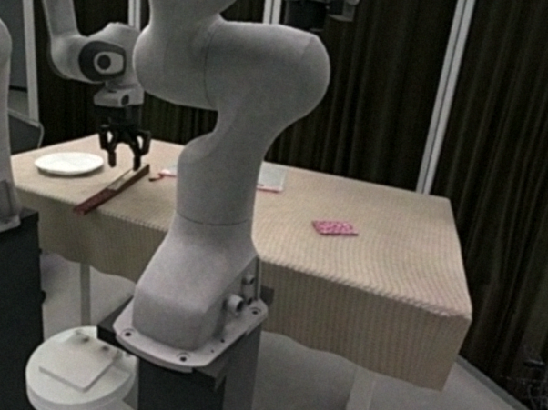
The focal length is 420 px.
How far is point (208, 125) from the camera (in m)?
1.69
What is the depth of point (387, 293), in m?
0.69
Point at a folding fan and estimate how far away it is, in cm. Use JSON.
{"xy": [115, 189], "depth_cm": 101.5}
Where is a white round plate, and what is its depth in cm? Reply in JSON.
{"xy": [57, 163], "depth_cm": 119.4}
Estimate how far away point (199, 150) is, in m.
0.52
